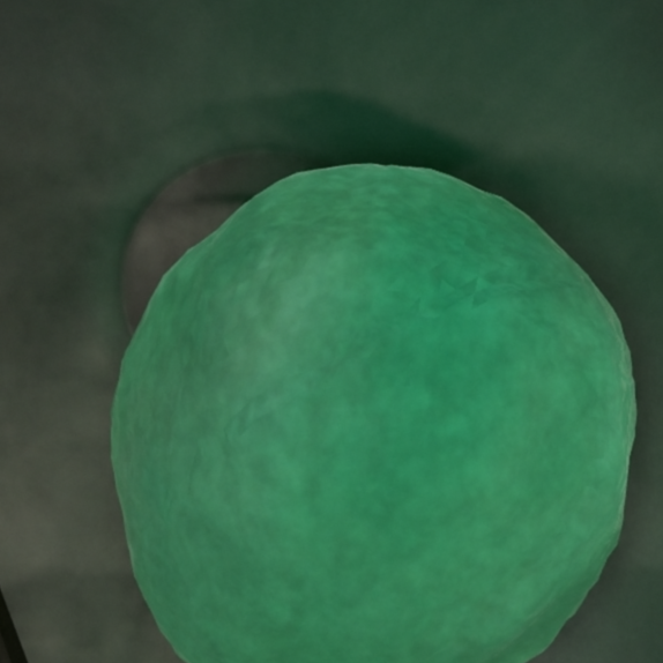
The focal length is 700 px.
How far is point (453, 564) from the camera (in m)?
0.065
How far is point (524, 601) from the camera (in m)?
0.069
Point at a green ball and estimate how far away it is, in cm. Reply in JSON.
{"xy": [374, 474], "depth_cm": 6.2}
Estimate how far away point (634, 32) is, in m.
0.076
